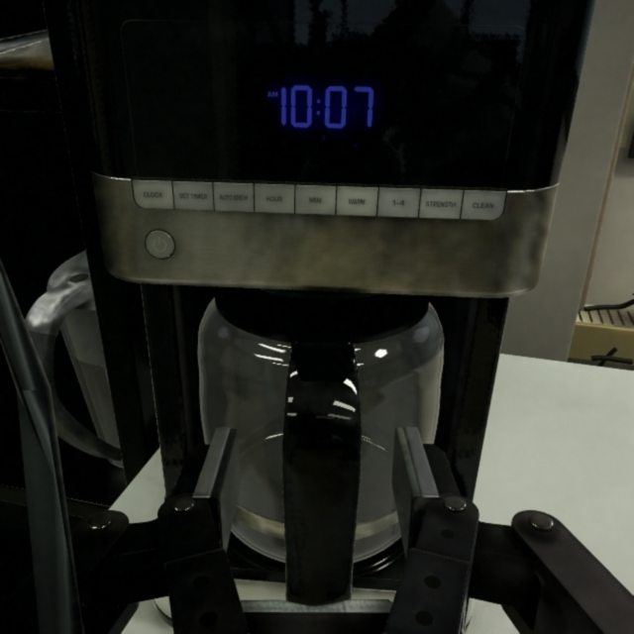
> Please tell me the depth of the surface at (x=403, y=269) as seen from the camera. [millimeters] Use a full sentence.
Relative to the camera, the surface at (x=403, y=269) sits at a depth of 234 mm.
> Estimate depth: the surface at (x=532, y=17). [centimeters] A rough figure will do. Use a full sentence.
The camera sees the surface at (x=532, y=17) at a depth of 19 cm.
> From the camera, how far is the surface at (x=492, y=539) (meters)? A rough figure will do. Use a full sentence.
The camera sees the surface at (x=492, y=539) at a depth of 0.13 m.
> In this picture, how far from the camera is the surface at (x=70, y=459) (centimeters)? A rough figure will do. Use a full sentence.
From the lens, the surface at (x=70, y=459) is about 68 cm away.
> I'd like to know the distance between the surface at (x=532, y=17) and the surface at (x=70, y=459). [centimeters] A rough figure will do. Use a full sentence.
The 3D distance between the surface at (x=532, y=17) and the surface at (x=70, y=459) comes to 67 cm.
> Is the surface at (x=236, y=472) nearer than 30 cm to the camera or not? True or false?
true
